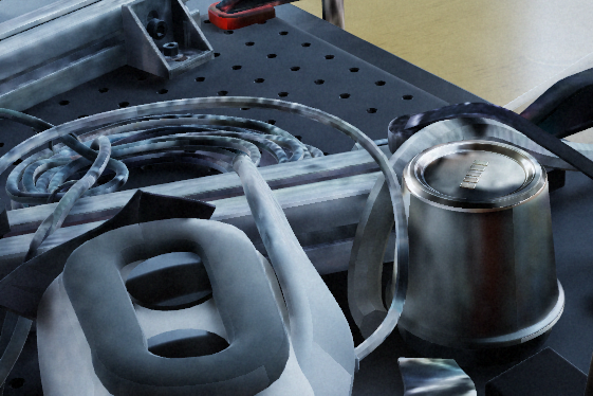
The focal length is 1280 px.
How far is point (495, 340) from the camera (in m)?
0.511
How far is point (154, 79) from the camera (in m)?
0.762
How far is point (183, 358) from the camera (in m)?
0.394
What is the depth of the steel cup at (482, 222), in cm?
52.4
